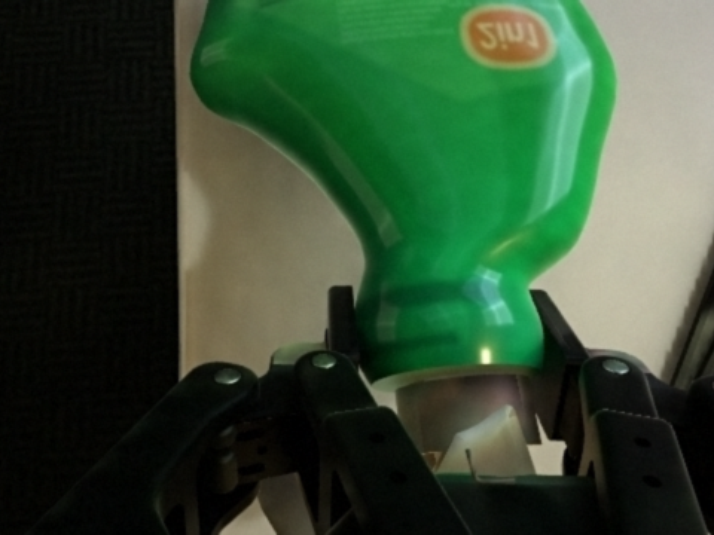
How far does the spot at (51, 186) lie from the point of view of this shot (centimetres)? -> 121.9cm
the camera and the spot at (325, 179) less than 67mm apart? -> no
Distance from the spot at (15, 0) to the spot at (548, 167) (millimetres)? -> 1508mm
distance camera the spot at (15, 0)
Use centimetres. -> 132.5cm
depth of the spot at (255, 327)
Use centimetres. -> 22.9cm
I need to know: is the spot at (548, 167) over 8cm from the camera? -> yes
